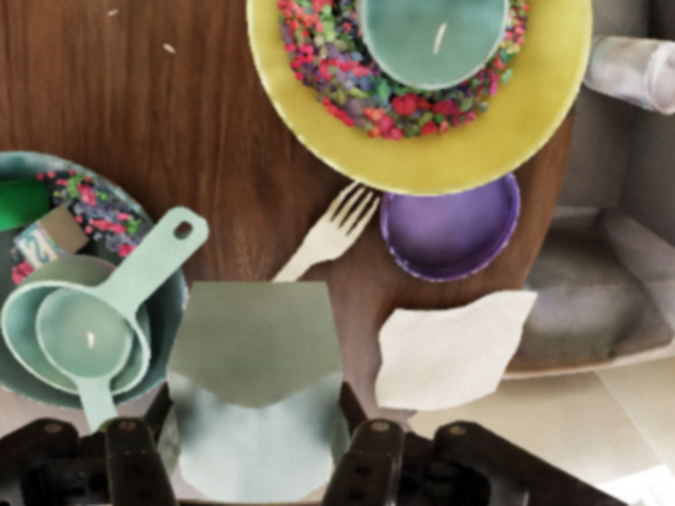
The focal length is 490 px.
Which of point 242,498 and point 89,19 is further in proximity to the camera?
point 89,19

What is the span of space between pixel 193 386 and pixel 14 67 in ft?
0.790

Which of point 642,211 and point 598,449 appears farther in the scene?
point 642,211

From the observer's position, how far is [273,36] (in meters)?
0.214

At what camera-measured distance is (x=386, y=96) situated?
24.8 cm

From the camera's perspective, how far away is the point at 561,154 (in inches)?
12.52

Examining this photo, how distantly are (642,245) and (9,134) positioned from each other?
1.160 metres

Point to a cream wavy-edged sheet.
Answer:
(478,351)

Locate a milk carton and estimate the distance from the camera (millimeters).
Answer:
(273,444), 129 millimeters

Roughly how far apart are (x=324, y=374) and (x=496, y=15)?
0.197 meters

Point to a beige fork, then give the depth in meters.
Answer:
(320, 237), 0.306 meters

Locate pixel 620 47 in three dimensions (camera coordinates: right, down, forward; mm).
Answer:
(606, -399, 846)

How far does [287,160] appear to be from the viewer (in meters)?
0.291

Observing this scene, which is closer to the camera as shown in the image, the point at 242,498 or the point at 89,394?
the point at 242,498

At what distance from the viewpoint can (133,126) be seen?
26.7cm

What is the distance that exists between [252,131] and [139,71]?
76mm

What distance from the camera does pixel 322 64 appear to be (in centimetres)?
23.2

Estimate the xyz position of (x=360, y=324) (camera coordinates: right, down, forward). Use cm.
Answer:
(1.7, 5.2, 35.5)

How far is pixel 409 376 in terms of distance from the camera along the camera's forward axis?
0.374 metres

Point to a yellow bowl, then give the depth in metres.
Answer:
(489,151), 0.253 metres

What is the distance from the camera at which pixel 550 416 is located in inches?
42.83
